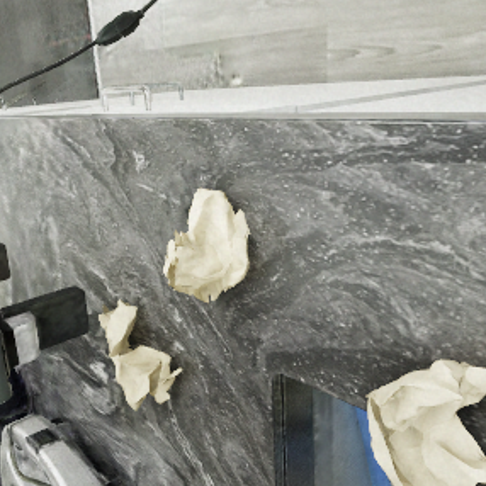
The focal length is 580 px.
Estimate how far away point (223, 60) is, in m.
1.578
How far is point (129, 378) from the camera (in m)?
0.547
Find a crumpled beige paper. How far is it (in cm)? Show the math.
Pixel: (189, 265)
Opposite edges: (189, 295), (232, 208)
Size in pixels = √((232 - 189)² + (295 - 208)²) = 97 px
True size ≈ 7.2 cm
Distance = focal length · true size / size in pixels = 580 · 7.2 / 97 = 43.1 cm
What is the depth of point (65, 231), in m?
0.640
